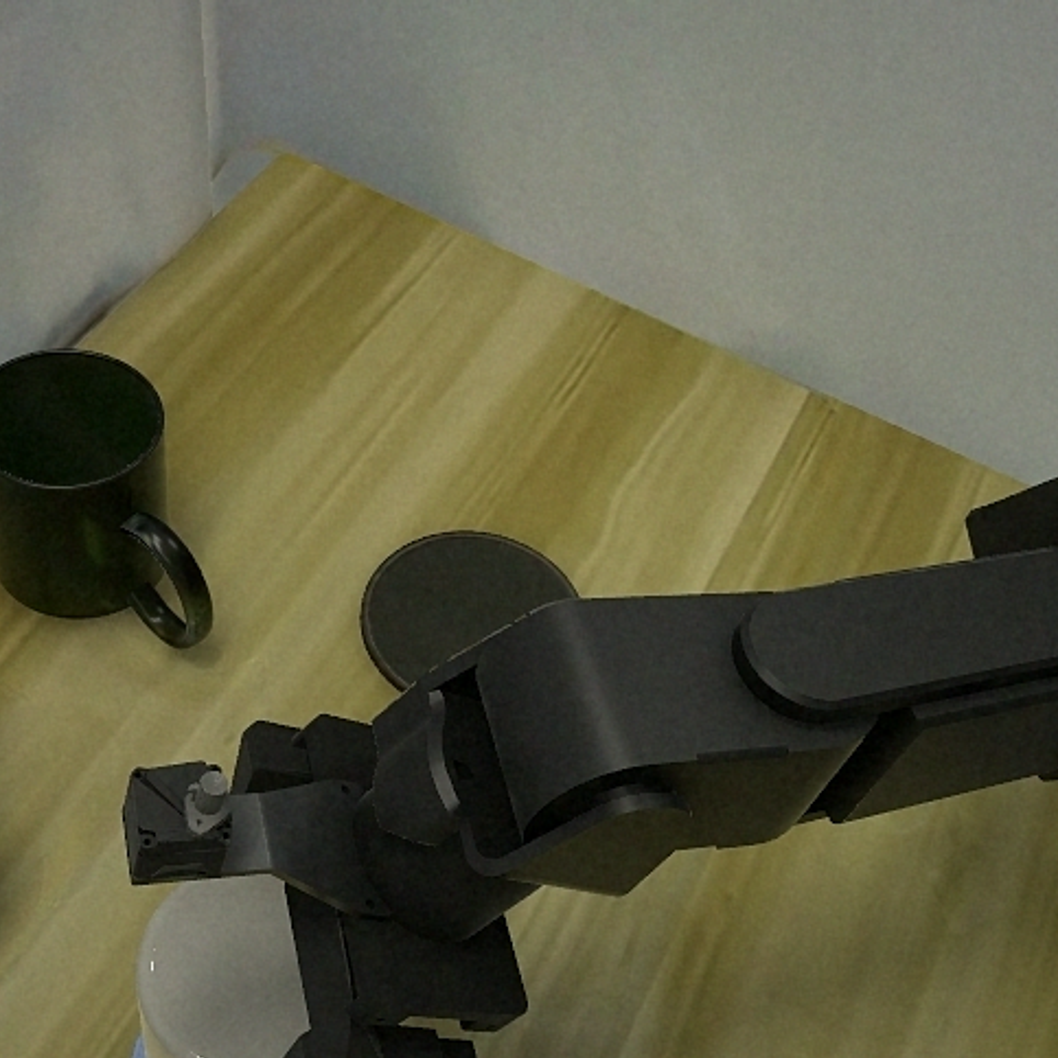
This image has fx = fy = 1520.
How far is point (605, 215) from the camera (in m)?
0.895
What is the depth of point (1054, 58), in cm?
71.5
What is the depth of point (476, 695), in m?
0.471
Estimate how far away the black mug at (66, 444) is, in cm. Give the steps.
Physical span ≈ 12.1 cm
Edge pixels: (43, 350), (110, 615)
Span in the image = √((110 - 43)² + (615 - 350)²) = 273 px
Distance from the camera = focal length × physical span / span in the image = 1520 × 12.1 / 273 = 67.4 cm
